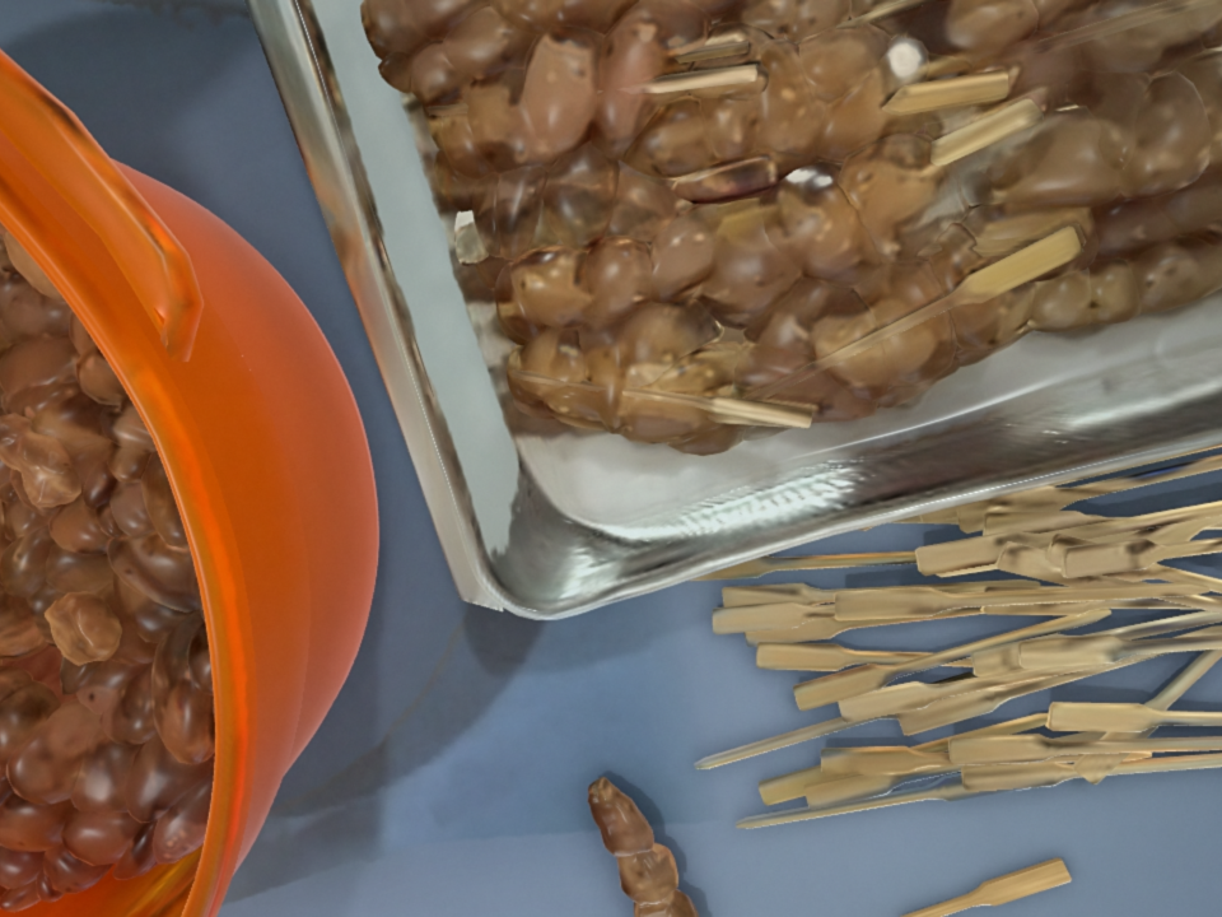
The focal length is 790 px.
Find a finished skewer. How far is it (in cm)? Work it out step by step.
Position in the image: (882, 331)
Edges: (878, 268), (938, 375)
Span in the image = √((938 - 878)² + (375 - 268)²) = 123 px
True span ≈ 3.8 cm
Depth = focal length · true span / span in the image = 790 · 3.8 / 123 = 24.4 cm
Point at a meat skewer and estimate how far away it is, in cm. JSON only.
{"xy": [646, 861], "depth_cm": 30.1}
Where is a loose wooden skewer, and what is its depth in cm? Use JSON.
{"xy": [1110, 554], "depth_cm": 24.0}
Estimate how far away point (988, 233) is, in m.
0.238
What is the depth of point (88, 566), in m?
0.285
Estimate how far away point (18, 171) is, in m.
0.168
